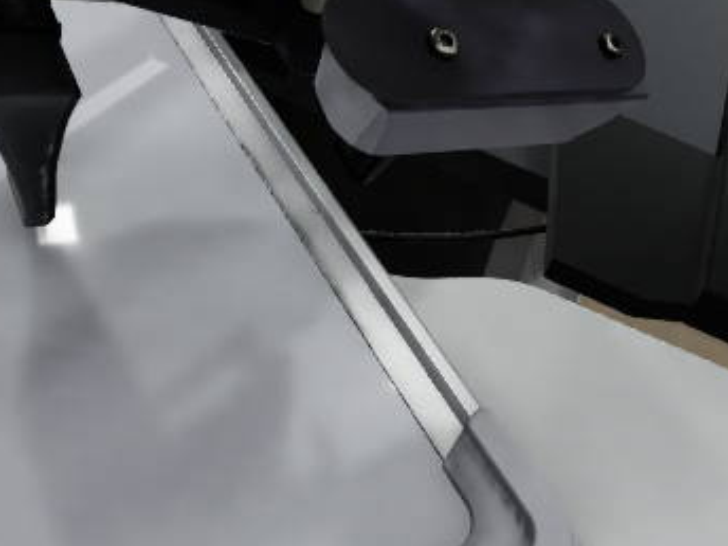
How far off is the spot at (233, 168) from whoever took this picture?
Approx. 25.0 cm
How far is the spot at (81, 415) from me, looking through this camera?
Approx. 18.5 cm
Estimate depth: the spot at (358, 191).
Approx. 53.7 cm
Could you check which is nearer to the camera, the spot at (85, 462) or the spot at (326, 255)?
The spot at (85, 462)
When you look at this picture and think about how far things are from the camera, which would you say is nearer, the spot at (125, 295) or the spot at (197, 485)?
The spot at (197, 485)
Give the 3D distance separating the spot at (233, 168) and the spot at (125, 295).
Approx. 6.2 cm
